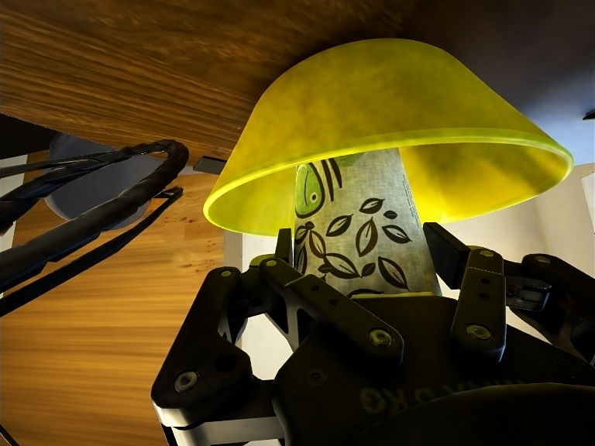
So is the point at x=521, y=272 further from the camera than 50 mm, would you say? yes
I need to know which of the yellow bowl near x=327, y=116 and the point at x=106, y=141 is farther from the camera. the point at x=106, y=141
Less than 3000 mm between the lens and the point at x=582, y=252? yes
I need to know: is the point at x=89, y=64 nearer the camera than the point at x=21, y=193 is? no
